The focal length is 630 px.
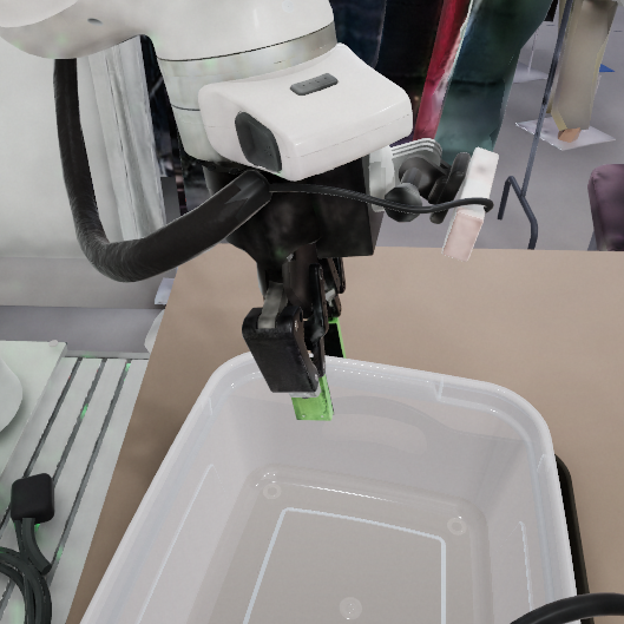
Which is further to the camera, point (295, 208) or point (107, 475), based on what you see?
point (107, 475)

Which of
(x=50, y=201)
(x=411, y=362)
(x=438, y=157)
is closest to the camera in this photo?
(x=438, y=157)

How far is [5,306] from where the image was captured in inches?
81.22

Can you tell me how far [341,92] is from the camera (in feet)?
0.871

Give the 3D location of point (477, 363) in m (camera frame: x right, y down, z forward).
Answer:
(0.152, 0.048, 0.580)

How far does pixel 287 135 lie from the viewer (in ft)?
0.810

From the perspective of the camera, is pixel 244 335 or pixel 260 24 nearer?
pixel 260 24

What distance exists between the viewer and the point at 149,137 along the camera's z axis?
1.957 m

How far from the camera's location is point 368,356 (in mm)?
585

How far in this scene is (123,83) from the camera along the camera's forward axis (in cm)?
186.2

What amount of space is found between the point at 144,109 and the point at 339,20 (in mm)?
708

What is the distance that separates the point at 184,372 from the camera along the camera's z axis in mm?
566

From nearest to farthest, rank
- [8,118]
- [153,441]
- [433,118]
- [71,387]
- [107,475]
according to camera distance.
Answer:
1. [153,441]
2. [107,475]
3. [71,387]
4. [433,118]
5. [8,118]

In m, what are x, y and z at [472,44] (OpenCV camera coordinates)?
(0.400, -0.668, 1.548)

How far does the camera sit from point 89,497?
2.033ft

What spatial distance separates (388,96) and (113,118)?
6.059ft

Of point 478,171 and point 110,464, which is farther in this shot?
point 110,464

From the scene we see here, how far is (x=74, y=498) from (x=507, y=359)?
0.433m

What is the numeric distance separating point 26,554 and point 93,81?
1638 millimetres

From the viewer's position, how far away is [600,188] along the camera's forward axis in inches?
55.41

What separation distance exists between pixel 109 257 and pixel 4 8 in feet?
0.401

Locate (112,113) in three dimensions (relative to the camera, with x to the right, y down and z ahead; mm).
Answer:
(-607, -604, 1915)

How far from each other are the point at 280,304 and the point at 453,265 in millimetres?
415
